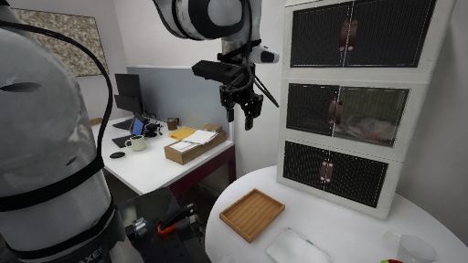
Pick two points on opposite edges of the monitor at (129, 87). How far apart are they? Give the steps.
Physical size: about 37.0 cm
Edges: (129, 74), (129, 111)
Size in the image = 111 - 74 = 37 px
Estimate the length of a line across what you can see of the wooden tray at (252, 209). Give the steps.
Physical size: about 13.4 cm
Edges: (243, 201), (263, 223)
Size in the image = sqrt((263 - 243)^2 + (223 - 201)^2) = 30 px
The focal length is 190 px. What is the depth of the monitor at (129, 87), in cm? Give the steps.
Depth = focal length * physical size / size in the image = 190 * 37.0 / 37 = 190.0 cm
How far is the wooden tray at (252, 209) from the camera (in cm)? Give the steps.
Depth = focal length * physical size / size in the image = 190 * 13.4 / 30 = 84.9 cm
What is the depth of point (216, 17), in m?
0.321
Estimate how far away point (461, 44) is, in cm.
70.4
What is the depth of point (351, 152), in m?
0.745
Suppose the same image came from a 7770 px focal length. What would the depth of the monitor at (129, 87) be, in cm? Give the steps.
Depth = focal length * physical size / size in the image = 7770 * 37.0 / 37 = 7770.0 cm
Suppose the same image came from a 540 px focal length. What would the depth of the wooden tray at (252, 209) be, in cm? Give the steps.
Depth = focal length * physical size / size in the image = 540 * 13.4 / 30 = 241.2 cm
